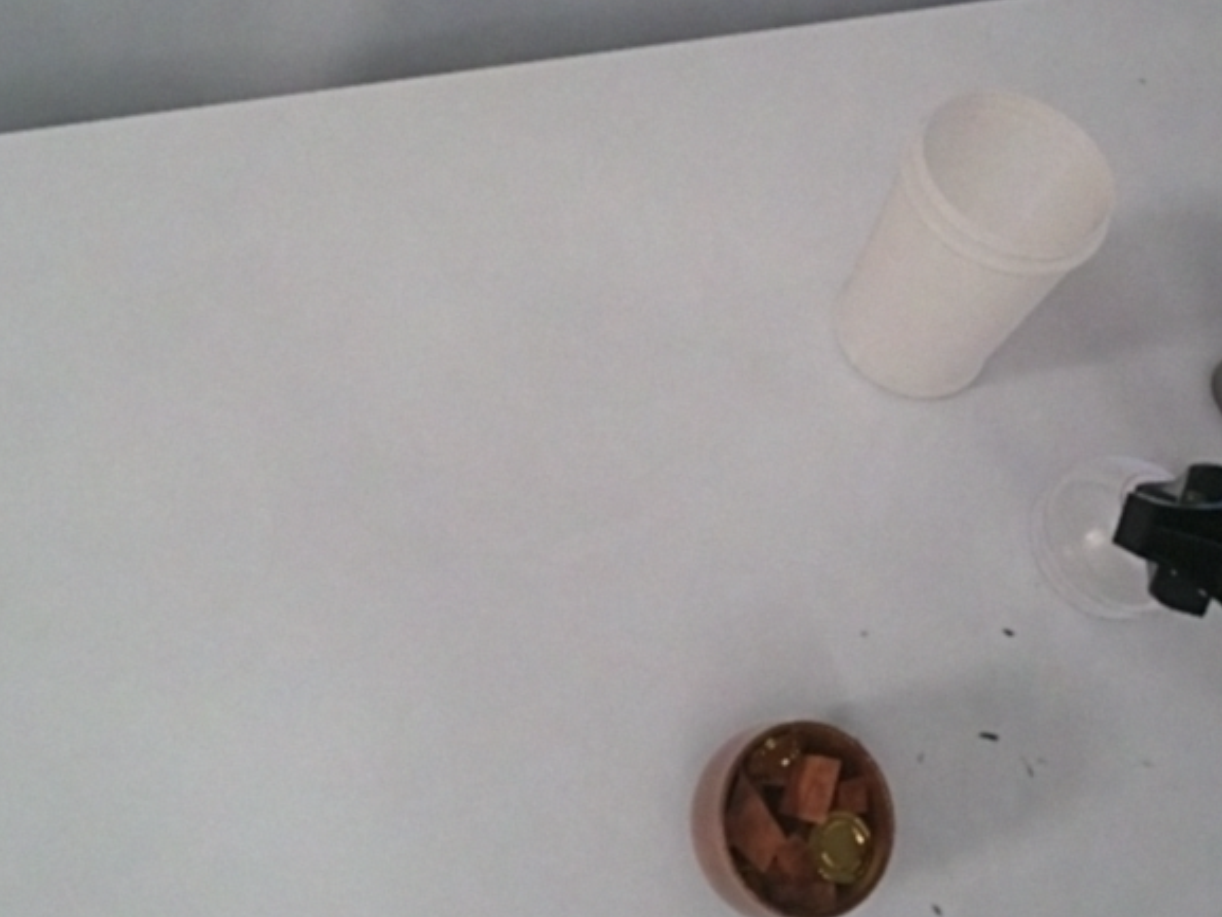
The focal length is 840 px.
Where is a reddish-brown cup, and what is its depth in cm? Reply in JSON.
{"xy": [714, 862], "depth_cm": 30.5}
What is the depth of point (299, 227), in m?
0.470
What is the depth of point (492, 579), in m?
0.400
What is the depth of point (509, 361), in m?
0.454
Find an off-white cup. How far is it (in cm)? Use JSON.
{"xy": [1000, 183], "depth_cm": 45.5}
